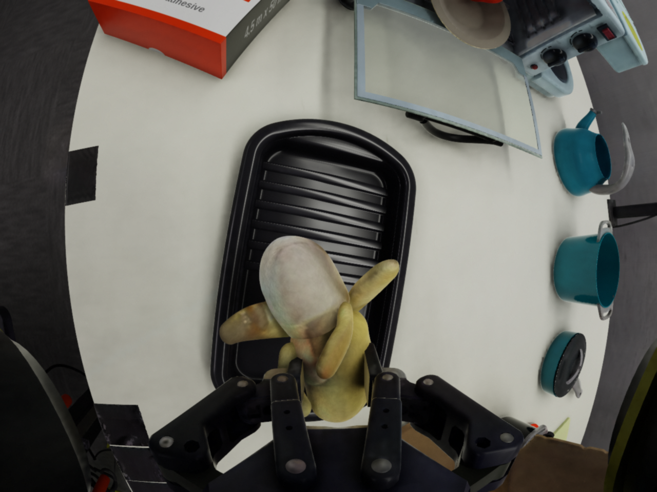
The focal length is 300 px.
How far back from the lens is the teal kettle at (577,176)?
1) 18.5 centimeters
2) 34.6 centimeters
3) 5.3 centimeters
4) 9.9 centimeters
2) 34.6 centimeters
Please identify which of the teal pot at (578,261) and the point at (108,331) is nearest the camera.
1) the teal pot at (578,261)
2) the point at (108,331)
2) the point at (108,331)
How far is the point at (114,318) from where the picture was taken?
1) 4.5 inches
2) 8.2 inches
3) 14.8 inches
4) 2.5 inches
2) 8.2 inches
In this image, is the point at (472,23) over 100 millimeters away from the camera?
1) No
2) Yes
2) Yes
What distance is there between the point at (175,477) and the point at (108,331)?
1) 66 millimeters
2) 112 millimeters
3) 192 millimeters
3) 192 millimeters
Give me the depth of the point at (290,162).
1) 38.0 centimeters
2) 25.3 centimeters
2) 25.3 centimeters
